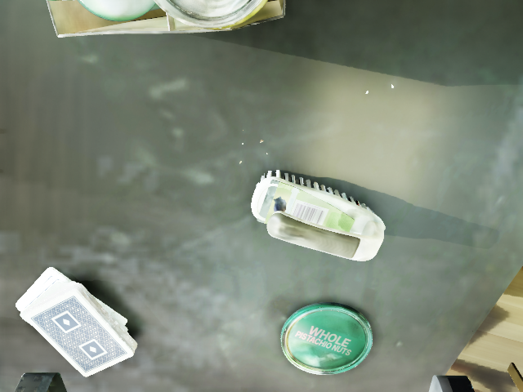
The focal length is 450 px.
Is the white scrub brush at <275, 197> leftward or rightward of the gripper? -> right
which way to nudge the arm for the green round lid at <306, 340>, left or right -> right
Find the left/right offset of the spot at <222, 100> relative to the tips of the gripper. Give it in centimeters. -> left by 2.6
How far ahead along the tool axis is the spot at <436, 71> from the TCP (centimeters)? Digits only. -> 24.3
From the wrist camera, does the spot at <436, 71> show up left or right of the gripper? -> right
What's the remaining forward stroke to the green round lid (centimeters)? Digits only. -> 21.0
